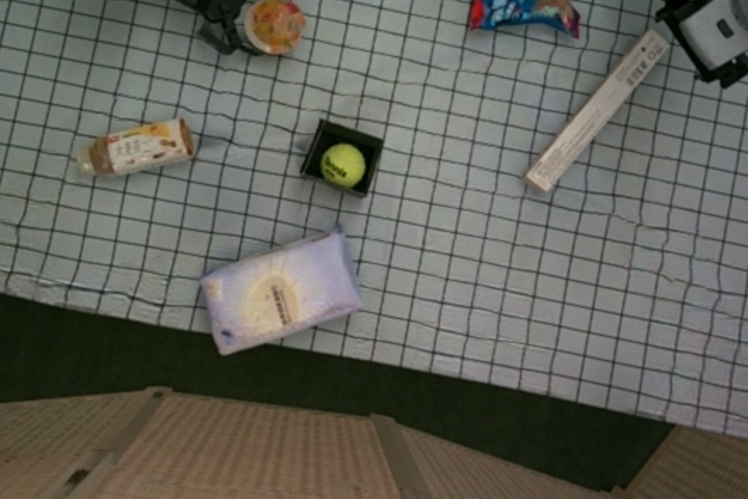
The longest visible dimension of the drink bottle @ [107, 162] is six inches.
The distance from the camera to the orange fruit jelly cup is forty-seven inches.
The estimated distance from the long white box @ [641, 54] to the drink bottle @ [107, 162] is thirty-three inches.
